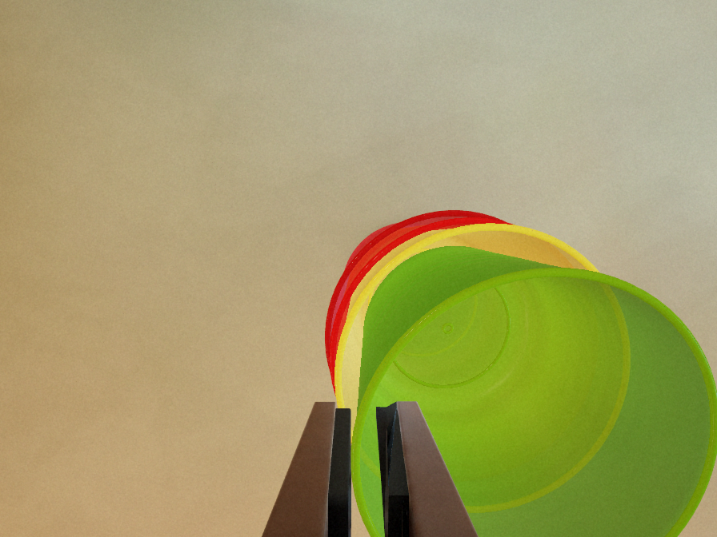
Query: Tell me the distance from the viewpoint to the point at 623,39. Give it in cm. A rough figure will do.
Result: 27 cm.
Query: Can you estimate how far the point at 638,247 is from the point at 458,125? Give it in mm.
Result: Estimated: 94 mm.
